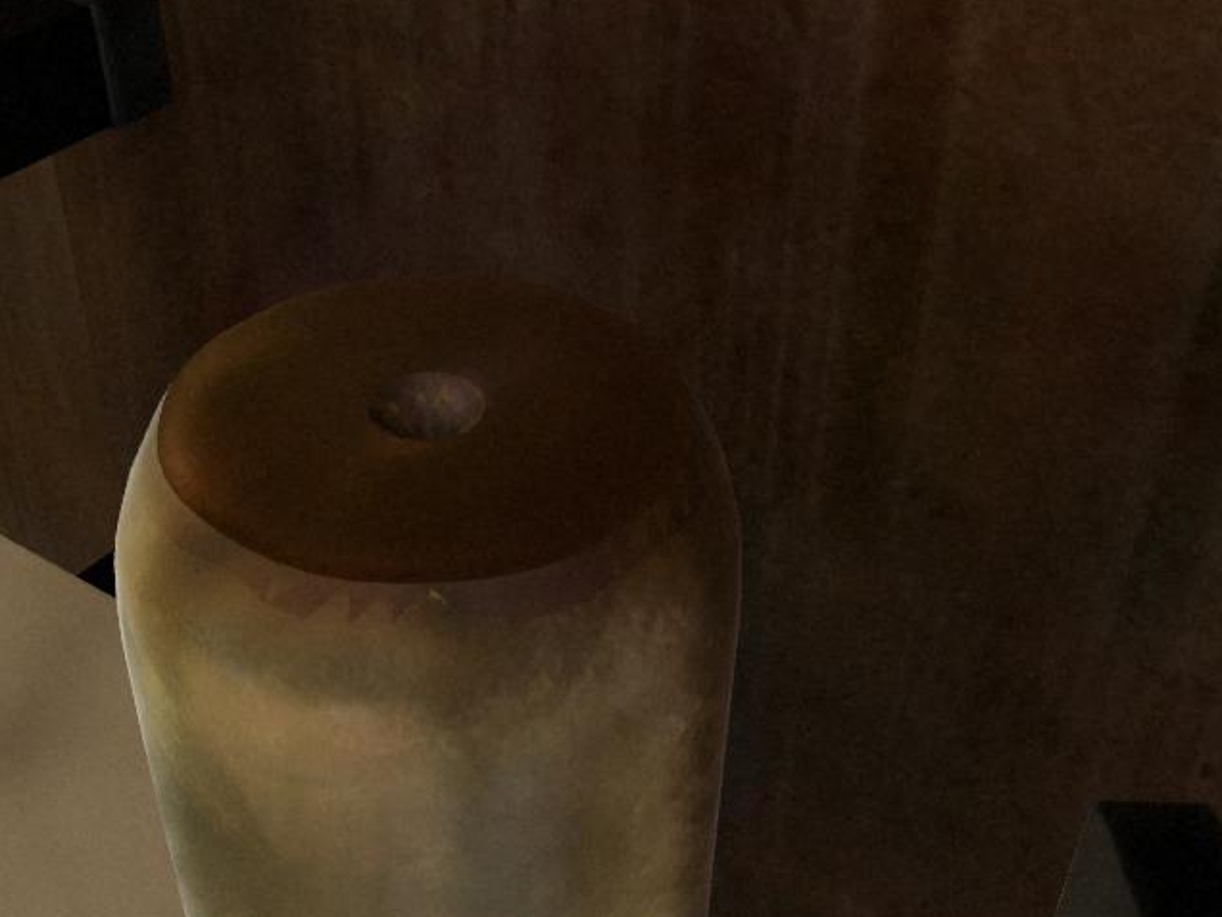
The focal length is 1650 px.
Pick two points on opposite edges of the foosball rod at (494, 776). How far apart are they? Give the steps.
Physical size ≈ 3.2 cm
Edges: (152, 776), (721, 776)
Apparent size = 721 − 152 = 569 px
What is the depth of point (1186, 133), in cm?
88.3
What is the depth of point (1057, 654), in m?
1.123
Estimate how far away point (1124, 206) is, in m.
0.925
